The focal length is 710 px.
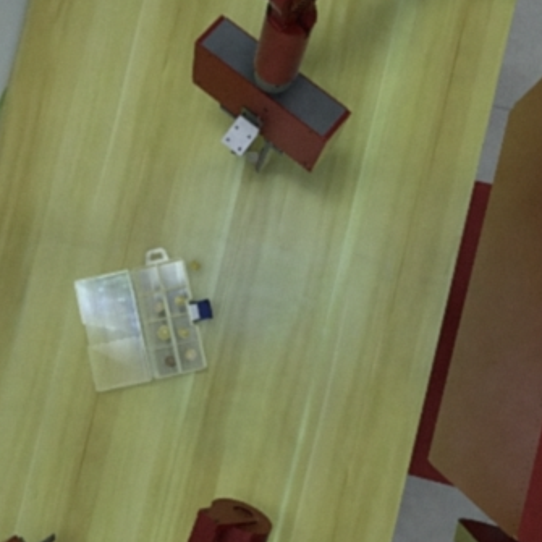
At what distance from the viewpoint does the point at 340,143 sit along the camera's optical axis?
897 millimetres

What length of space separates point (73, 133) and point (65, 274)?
0.181 metres

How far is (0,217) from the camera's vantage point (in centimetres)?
89.6

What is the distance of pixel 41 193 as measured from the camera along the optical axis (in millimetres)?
898

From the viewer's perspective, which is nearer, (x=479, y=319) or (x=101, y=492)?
(x=479, y=319)

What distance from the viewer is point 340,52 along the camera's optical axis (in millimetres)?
906

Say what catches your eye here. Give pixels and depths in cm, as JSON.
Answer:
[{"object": "clear plastic compartment box", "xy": [123, 353], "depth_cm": 85.3}]

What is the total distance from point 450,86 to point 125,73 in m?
0.407

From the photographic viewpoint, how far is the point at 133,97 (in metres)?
0.905

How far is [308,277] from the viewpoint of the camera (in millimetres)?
885

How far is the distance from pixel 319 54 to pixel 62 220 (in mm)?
386

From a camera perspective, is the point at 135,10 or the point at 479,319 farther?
the point at 135,10

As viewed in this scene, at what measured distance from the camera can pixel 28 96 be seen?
908mm

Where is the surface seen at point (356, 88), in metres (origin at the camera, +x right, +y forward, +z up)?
(0.105, 0.902, 0.227)

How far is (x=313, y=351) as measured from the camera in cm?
87.8

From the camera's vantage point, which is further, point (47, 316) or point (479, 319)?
point (47, 316)

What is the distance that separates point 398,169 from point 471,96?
125mm

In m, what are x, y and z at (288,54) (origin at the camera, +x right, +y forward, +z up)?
(0.014, 0.626, 0.188)
